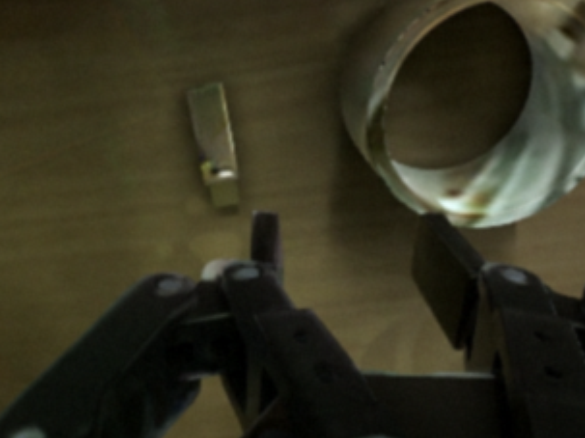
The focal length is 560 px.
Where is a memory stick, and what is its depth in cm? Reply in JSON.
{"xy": [215, 159], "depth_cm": 24.6}
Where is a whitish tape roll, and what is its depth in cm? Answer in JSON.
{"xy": [558, 39], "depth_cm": 20.9}
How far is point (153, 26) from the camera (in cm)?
23.4
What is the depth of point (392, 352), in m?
0.291
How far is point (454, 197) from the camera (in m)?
0.224
